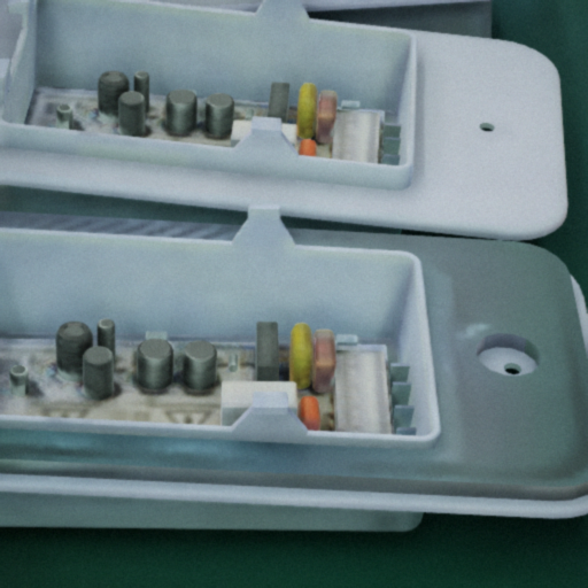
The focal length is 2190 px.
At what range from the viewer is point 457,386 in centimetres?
54.2

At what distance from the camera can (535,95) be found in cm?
65.9

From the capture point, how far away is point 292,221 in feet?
2.042

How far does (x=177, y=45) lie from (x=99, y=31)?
24 millimetres

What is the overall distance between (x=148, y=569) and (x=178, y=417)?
0.044 metres

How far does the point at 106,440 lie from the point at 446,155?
0.535 feet

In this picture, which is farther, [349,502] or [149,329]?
[149,329]

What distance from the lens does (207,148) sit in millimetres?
609

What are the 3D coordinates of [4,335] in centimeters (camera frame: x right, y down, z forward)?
(-7.8, 1.1, 59.0)

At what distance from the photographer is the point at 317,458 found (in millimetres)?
516

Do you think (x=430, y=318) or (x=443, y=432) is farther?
(x=430, y=318)

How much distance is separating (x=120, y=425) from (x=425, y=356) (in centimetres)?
8.1

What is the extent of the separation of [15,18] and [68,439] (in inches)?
7.71

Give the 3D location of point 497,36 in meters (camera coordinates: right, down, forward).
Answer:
(0.068, -0.086, 0.732)

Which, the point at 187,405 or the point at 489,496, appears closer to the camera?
the point at 489,496

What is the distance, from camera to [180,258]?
577 millimetres

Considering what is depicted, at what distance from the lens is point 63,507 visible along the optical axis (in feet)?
1.742

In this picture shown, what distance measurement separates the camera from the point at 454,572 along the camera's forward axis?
53.3 centimetres

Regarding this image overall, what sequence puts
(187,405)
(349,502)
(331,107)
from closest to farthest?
(349,502) → (187,405) → (331,107)

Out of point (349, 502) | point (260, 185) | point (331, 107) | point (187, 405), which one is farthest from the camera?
point (331, 107)

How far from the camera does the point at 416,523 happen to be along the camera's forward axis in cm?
53.9

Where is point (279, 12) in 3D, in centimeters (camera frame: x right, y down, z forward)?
(-0.4, -8.6, 66.5)

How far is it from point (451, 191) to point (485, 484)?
0.411 ft
